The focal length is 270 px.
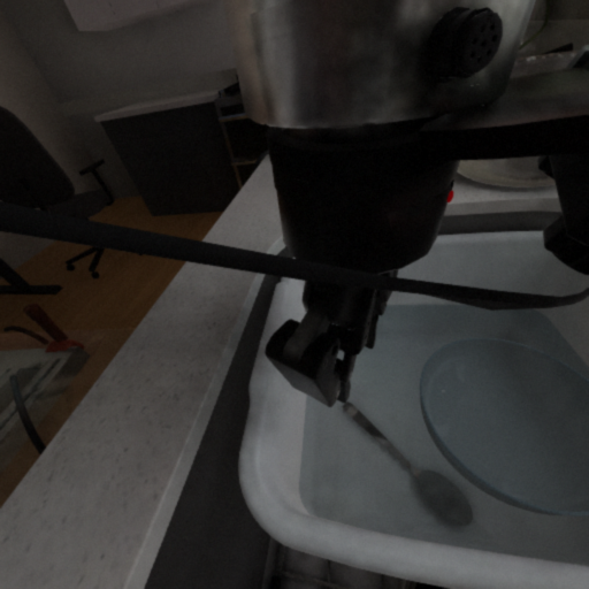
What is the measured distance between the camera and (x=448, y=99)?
0.215 ft

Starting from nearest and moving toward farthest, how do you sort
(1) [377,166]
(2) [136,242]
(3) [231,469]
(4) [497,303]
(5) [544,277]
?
1. (2) [136,242]
2. (4) [497,303]
3. (1) [377,166]
4. (3) [231,469]
5. (5) [544,277]

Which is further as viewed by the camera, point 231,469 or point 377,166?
point 231,469

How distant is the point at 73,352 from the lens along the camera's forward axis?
0.45m

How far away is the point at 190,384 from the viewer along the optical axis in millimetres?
198

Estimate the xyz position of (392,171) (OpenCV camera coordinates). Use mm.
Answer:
(29, -36, 80)

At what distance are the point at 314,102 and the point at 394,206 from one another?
39mm

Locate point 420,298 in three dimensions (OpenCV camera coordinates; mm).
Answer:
(184, 6, 392)

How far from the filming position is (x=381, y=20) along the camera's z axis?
5.6 cm

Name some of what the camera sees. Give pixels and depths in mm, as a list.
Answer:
- wire sink grid (275,584): 267 mm

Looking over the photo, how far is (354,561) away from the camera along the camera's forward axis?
146 millimetres

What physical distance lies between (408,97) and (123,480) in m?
0.22

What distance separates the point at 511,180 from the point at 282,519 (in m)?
0.41

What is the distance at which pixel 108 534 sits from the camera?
140 millimetres

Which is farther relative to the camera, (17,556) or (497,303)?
(17,556)

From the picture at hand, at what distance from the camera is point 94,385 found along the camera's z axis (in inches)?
8.30

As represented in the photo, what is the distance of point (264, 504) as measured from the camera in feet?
0.55

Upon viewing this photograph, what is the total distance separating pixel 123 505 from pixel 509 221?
0.46m
